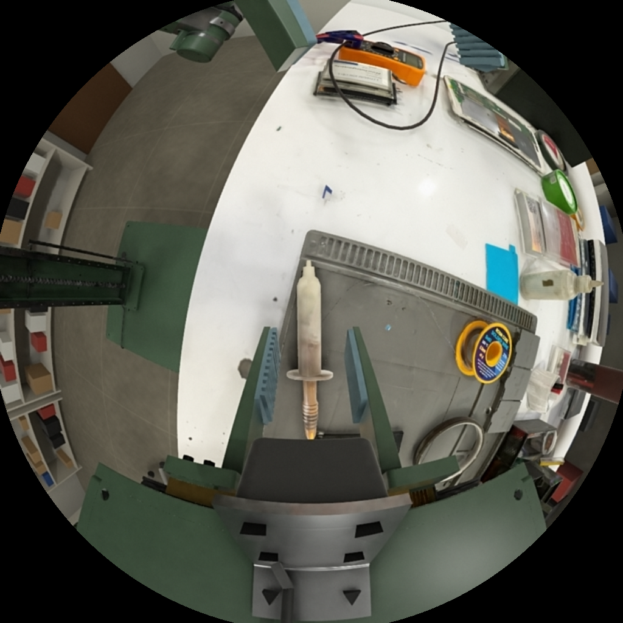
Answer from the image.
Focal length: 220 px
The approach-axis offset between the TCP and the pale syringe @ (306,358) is 17 mm.
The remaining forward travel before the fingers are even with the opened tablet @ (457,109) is 167 mm.
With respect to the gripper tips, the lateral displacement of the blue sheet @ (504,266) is 210 mm right.
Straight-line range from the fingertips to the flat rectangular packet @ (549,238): 313 mm.
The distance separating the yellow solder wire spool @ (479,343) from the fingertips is 142 mm.
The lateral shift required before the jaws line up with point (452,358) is 134 mm right.
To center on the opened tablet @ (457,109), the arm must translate right.
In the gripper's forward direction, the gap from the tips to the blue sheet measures 77 mm.
